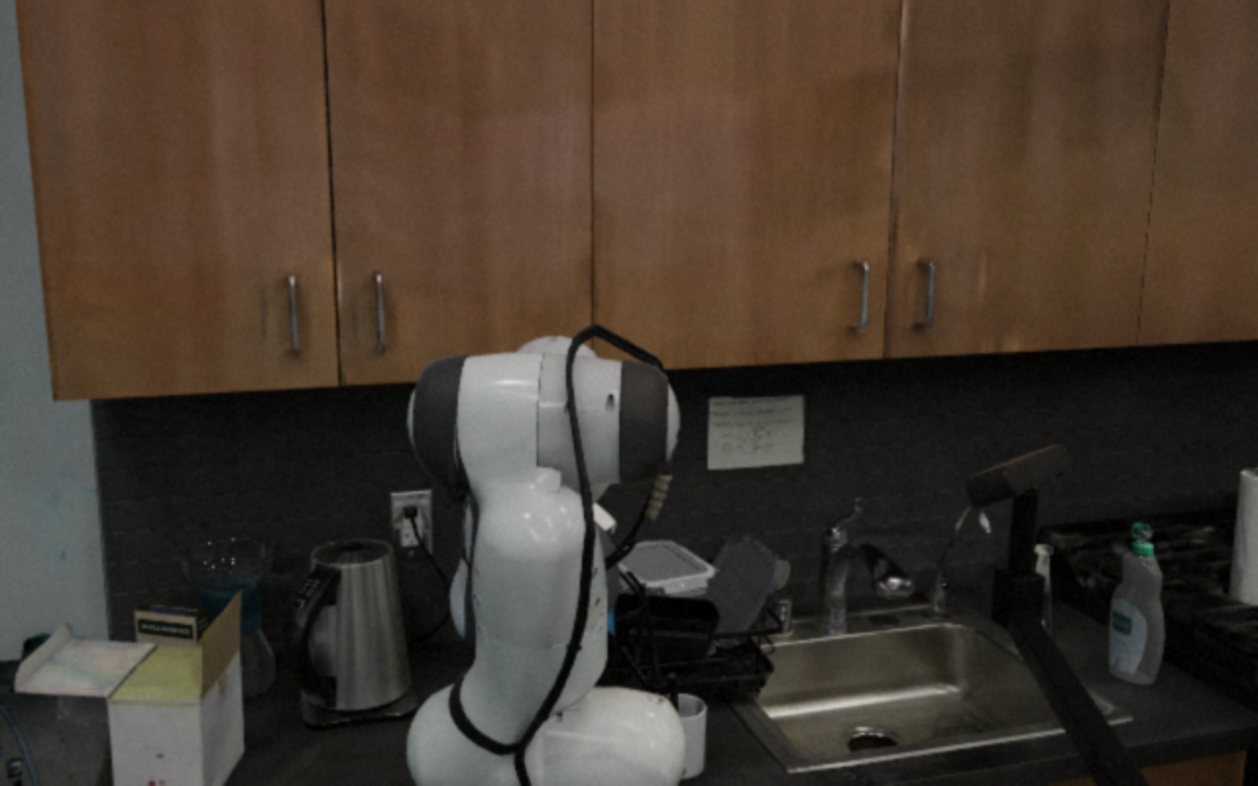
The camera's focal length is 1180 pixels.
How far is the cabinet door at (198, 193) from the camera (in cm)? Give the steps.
Real span ≈ 34.4 cm
Edges: (33, 201), (329, 187)
Span in pixels = √((329 - 33)² + (201 - 187)²) = 296 px
Distance = focal length · real span / span in pixels = 1180 · 34.4 / 296 = 137.1 cm
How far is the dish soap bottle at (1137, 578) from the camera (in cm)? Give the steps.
Real span ≈ 24.9 cm
Edges: (1137, 522), (1137, 683)
Span in pixels = 683 - 522 = 161 px
Distance = focal length · real span / span in pixels = 1180 · 24.9 / 161 = 182.5 cm
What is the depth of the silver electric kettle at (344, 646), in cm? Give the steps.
Real span ≈ 24.6 cm
Edges: (330, 542), (353, 713)
Span in pixels = √((353 - 330)² + (713 - 542)²) = 173 px
Distance = focal length · real span / span in pixels = 1180 · 24.6 / 173 = 167.8 cm
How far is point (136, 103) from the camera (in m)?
1.417
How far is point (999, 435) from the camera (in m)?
2.219
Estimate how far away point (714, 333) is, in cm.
169.2
